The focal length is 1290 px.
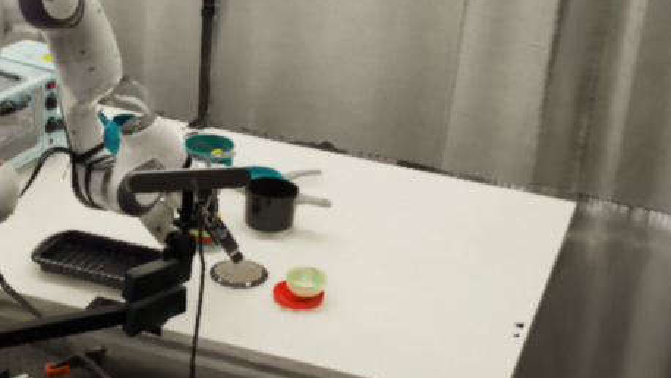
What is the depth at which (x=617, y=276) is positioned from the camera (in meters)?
3.293

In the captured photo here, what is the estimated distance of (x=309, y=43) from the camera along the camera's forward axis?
3208 mm

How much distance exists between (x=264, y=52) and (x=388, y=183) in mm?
538

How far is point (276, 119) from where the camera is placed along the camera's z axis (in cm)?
331.7

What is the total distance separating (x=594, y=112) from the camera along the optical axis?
3.211 metres

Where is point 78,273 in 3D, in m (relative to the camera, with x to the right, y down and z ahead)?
(-0.477, 0.156, 2.401)

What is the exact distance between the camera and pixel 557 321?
345.5 centimetres

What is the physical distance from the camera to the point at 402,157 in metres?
3.295

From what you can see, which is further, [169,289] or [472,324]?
[472,324]

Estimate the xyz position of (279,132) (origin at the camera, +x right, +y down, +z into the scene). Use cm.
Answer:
(-14.5, -14.6, 332.9)

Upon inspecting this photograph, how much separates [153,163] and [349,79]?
3.495 feet

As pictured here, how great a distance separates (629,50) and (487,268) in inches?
31.02

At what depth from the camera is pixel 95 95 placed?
216.8 cm

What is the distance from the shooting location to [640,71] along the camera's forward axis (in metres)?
3.075

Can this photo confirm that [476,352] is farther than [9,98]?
No

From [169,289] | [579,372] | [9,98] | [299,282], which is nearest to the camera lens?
[169,289]

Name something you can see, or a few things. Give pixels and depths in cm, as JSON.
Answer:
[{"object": "black baking pan", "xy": [87, 260], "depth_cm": 249.6}, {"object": "pot lid", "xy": [229, 274], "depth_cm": 247.8}, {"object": "black pot", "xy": [274, 204], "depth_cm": 263.6}, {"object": "pale green bowl", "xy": [302, 276], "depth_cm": 246.7}]

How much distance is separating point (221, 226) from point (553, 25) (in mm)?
1087
